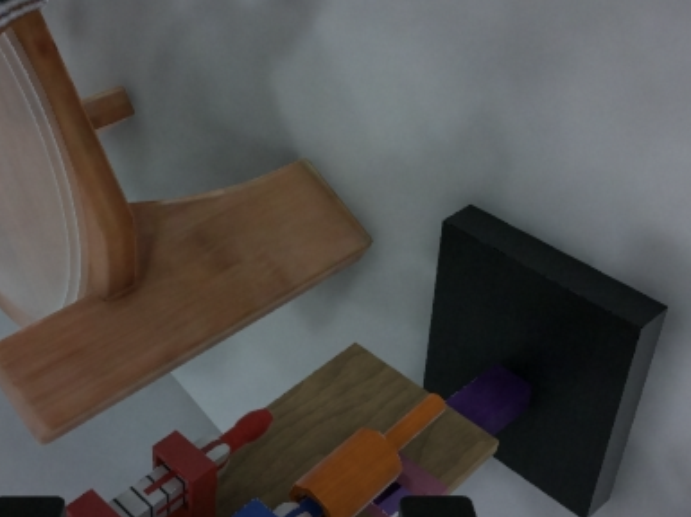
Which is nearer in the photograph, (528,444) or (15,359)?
(15,359)

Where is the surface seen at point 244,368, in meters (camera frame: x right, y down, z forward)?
(-0.049, 0.054, 0.481)

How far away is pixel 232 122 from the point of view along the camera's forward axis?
40.2 cm

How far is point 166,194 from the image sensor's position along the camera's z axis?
466 millimetres

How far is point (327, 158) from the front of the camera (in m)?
0.368

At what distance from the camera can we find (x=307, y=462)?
271 millimetres

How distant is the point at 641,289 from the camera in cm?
29.0

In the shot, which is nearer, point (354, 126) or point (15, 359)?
point (15, 359)

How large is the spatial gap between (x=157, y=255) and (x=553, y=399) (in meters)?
0.135

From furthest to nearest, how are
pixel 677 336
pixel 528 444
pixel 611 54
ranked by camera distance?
pixel 528 444, pixel 677 336, pixel 611 54

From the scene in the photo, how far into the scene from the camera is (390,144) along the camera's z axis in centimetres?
34.0

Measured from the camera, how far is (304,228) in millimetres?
356

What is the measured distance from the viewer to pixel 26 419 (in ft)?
0.958

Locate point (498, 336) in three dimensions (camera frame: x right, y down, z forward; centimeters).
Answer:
(4.8, 2.5, 31.8)

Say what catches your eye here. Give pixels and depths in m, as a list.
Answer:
- wooden dispenser stand (218, 248): 0.338 m
- orange cylinder (349, 467): 0.239 m
- red thermometer (140, 496): 0.230 m

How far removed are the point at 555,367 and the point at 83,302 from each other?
14.7 cm

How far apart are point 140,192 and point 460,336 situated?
21.4 centimetres

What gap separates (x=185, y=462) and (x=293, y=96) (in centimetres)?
17.2
